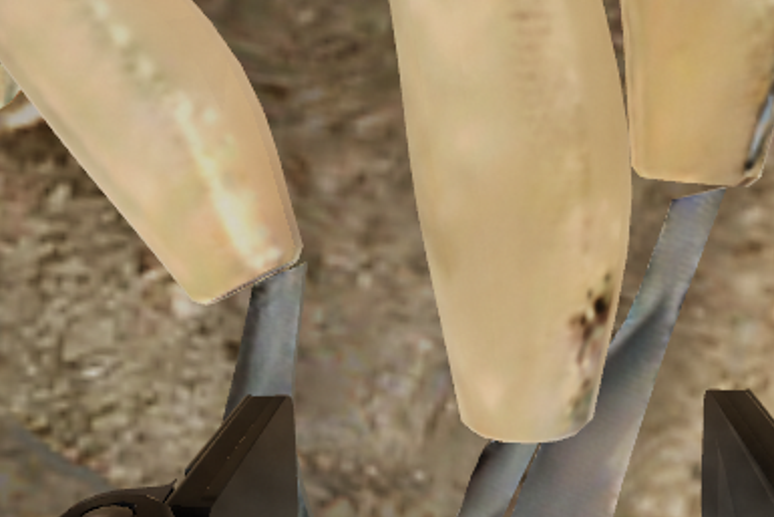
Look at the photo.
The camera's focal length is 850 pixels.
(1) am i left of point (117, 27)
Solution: No.
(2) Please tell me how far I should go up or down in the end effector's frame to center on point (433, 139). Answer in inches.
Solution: Move 1.8 in up.
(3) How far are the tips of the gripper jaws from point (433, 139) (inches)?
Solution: Roughly 2.6 in.
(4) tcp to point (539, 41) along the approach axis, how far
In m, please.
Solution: 0.042 m ahead.
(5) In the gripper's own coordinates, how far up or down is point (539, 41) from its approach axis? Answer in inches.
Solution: The gripper should go 2.5 in up.
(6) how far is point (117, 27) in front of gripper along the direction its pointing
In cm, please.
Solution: I'd say 5.4 cm.
